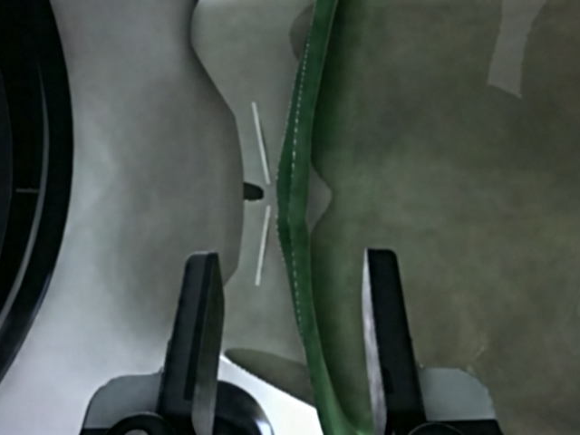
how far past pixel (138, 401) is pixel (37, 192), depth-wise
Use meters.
0.074 metres
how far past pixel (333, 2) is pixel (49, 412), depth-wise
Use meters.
0.033 metres
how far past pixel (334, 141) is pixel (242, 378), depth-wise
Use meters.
0.085 metres
